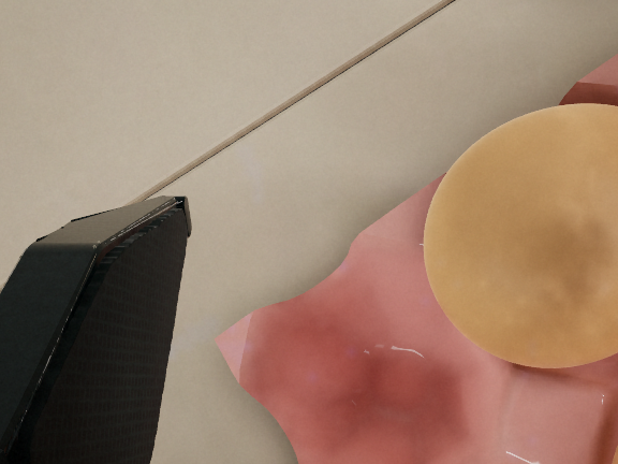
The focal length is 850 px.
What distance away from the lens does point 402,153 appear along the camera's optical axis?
0.201 meters

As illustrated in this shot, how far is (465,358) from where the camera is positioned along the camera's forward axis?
0.577 feet

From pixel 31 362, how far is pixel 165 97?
0.536 ft

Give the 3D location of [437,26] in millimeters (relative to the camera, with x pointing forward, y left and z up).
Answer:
(205, -31, 50)

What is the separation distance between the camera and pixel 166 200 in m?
0.107

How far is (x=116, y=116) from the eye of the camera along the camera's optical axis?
0.228m

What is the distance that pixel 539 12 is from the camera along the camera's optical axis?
0.649ft

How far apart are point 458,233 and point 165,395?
106 mm

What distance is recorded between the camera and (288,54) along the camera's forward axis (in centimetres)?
21.6

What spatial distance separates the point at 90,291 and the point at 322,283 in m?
0.099

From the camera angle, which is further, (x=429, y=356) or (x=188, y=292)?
(x=188, y=292)

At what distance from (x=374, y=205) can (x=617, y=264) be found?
0.086 metres

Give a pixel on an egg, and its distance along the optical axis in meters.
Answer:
(552, 187), 0.122 meters

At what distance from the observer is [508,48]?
198 mm

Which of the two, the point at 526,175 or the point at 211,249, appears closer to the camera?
the point at 526,175

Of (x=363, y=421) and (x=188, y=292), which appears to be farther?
(x=188, y=292)

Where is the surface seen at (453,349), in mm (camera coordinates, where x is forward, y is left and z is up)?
(180, -31, -25)

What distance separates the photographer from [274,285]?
0.671ft
